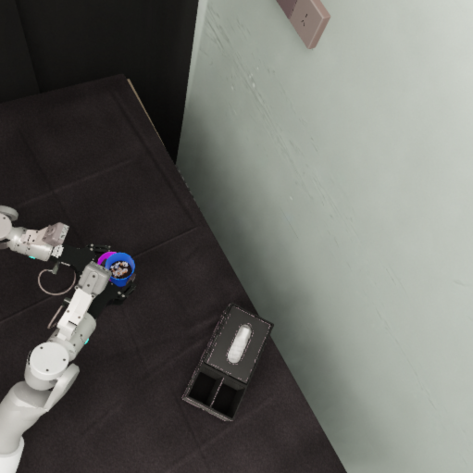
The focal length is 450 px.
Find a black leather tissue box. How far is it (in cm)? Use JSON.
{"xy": [222, 392], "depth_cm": 118.3}
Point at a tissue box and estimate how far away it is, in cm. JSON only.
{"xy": [239, 370], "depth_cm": 112.1}
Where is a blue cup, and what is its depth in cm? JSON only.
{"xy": [118, 255], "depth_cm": 97.0}
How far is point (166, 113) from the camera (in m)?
1.888
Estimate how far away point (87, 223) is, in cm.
126.9
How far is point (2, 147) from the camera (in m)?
1.294
